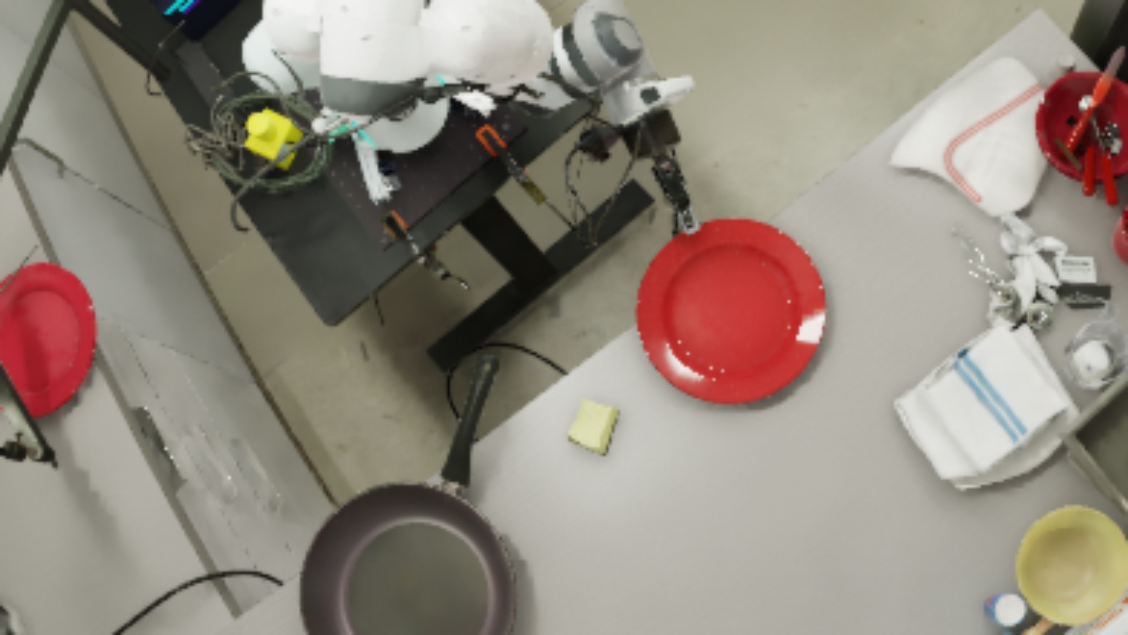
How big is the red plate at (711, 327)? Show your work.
Physical size: about 25.8 cm
Edges: (634, 311), (824, 311)
Apparent size = 824 - 634 = 190 px
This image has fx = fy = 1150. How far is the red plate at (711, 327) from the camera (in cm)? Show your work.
Depth = focal length * physical size / apparent size = 1150 * 25.8 / 190 = 156.2 cm
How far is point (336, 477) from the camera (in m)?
2.52
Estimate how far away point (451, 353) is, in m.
2.50
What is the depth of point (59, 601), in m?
1.57
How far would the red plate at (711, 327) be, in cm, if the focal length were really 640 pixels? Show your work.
Depth = focal length * physical size / apparent size = 640 * 25.8 / 190 = 86.9 cm
